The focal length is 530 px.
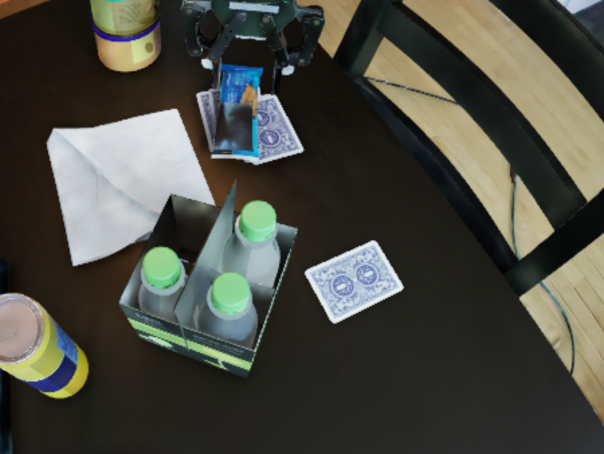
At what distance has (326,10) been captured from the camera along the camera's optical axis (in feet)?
5.97

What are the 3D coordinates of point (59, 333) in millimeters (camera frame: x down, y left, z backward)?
(83, 185, -377)

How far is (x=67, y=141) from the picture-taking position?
0.55m

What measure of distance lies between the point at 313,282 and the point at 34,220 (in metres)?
0.30

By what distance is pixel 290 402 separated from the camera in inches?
19.09

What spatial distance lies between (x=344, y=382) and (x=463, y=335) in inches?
5.53

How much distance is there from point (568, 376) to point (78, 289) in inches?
21.02

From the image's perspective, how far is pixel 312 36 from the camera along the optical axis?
1.649 feet

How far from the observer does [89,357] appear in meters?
0.47

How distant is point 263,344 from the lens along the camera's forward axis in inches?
19.94

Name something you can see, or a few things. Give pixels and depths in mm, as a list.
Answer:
- black wooden chair (499,124): 575 mm
- single playing card (355,285): 547 mm
- white folded paper (136,161): 569 mm

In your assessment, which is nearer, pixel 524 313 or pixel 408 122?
pixel 524 313

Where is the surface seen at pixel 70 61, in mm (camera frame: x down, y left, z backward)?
(-215, 302, -628)

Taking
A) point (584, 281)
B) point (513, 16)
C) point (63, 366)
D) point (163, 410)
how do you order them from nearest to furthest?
point (63, 366) → point (163, 410) → point (513, 16) → point (584, 281)

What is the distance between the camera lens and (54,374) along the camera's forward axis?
0.38 metres

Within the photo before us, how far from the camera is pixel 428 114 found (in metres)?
1.66

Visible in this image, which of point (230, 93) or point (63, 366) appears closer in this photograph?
point (63, 366)

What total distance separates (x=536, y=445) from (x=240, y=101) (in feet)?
1.65
